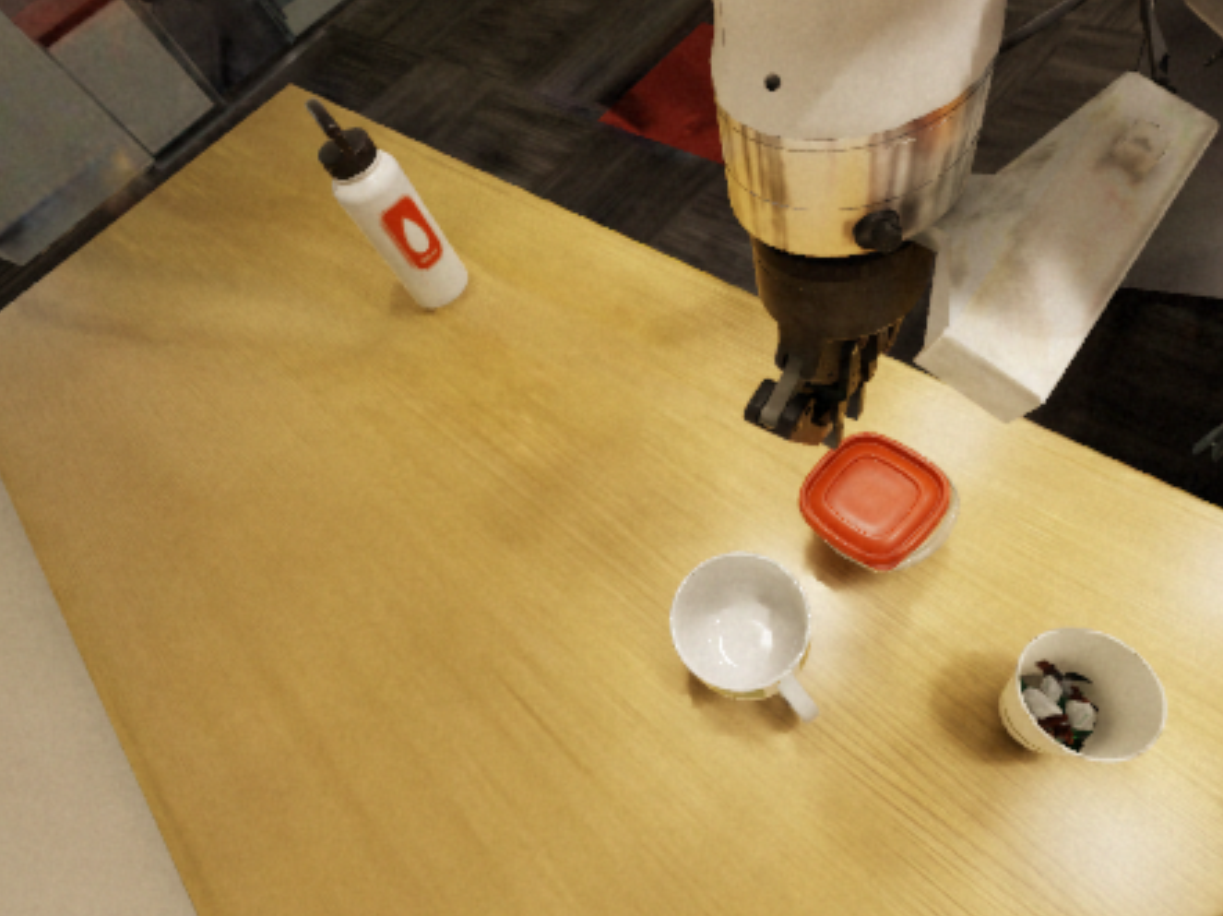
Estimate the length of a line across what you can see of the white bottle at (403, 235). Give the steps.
Real size ~ 20.7 cm
Edges: (362, 174), (448, 303)
Size in the image = sqrt((448 - 362)**2 + (303 - 174)**2) = 155 px
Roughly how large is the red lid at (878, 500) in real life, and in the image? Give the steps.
Real size ~ 11.3 cm
Edges: (819, 461), (929, 535)
Size in the image = sqrt((929 - 819)**2 + (535 - 461)**2) = 133 px
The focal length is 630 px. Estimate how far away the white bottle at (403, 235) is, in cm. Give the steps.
Distance = focal length * real size / size in the image = 630 * 20.7 / 155 = 84.1 cm
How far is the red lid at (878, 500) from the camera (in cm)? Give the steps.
Distance = focal length * real size / size in the image = 630 * 11.3 / 133 = 53.5 cm
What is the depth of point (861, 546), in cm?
54.3
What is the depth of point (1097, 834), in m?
0.479
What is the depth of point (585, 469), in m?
0.750
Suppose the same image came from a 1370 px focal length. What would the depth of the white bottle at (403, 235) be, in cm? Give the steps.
Distance = focal length * real size / size in the image = 1370 * 20.7 / 155 = 183.0 cm
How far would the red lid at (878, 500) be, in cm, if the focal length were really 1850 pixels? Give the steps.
Distance = focal length * real size / size in the image = 1850 * 11.3 / 133 = 157.2 cm
